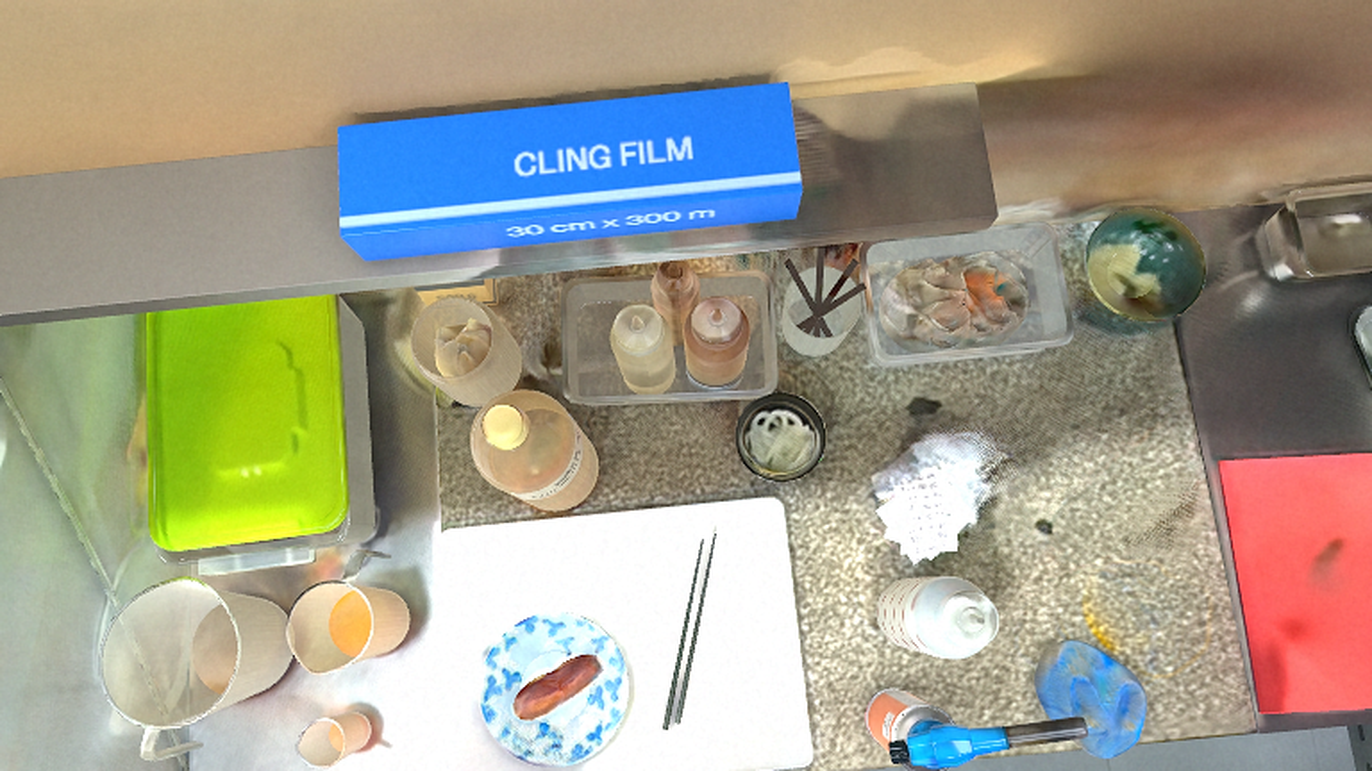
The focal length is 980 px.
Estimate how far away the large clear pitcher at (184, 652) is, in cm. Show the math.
Real span ≈ 14.6 cm
Endpoints: (135, 596), (230, 704)
Apparent span = √((230 - 135)² + (704 - 596)²) = 144 px
Depth = focal length × real span / apparent span = 980 × 14.6 / 144 = 99.4 cm
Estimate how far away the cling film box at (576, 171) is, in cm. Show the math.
Real span ≈ 36.1 cm
Endpoints: (339, 195), (796, 149)
Apparent span = √((796 - 339)² + (195 - 149)²) = 459 px
Depth = focal length × real span / apparent span = 980 × 36.1 / 459 = 77.1 cm
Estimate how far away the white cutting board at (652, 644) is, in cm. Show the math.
Real span ≈ 40.1 cm
Endpoints: (443, 666), (798, 630)
Apparent span = √((798 - 443)² + (666 - 630)²) = 357 px
Depth = focal length × real span / apparent span = 980 × 40.1 / 357 = 110.1 cm
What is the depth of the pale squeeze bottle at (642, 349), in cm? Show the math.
Real span ≈ 6.3 cm
Endpoints: (613, 353), (673, 345)
Apparent span = √((673 - 613)² + (353 - 345)²) = 61 px
Depth = focal length × real span / apparent span = 980 × 6.3 / 61 = 101.2 cm
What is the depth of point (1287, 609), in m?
1.100
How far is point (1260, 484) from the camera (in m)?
1.130
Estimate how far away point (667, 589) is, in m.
1.108
